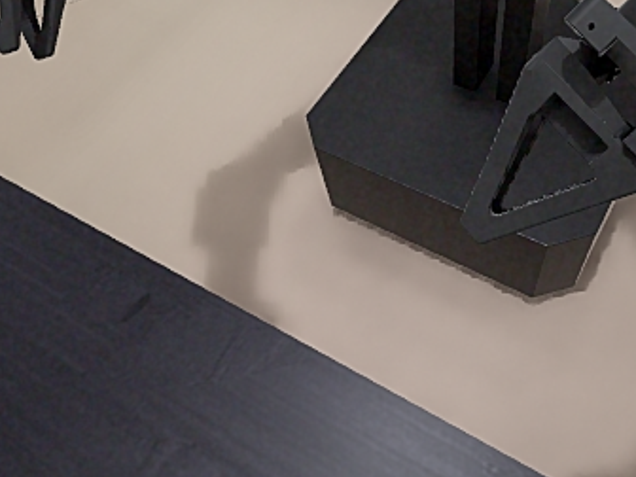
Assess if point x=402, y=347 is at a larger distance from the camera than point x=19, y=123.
nope
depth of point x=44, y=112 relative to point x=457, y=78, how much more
21.9 inches
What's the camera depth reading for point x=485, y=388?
43.8 inches
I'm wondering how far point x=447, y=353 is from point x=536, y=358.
6.8 inches
